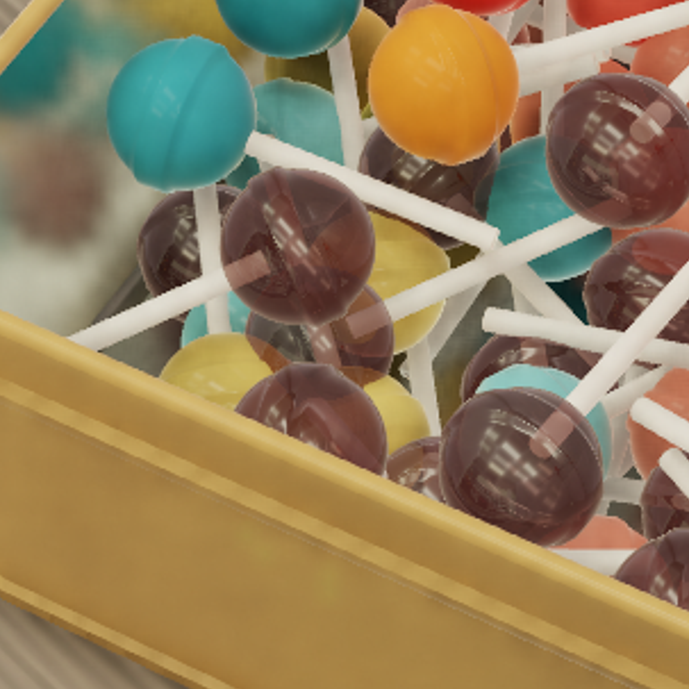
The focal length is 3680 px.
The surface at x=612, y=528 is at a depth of 355 mm.
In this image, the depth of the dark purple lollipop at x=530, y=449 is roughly 339 mm.
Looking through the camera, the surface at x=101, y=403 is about 340 mm away.
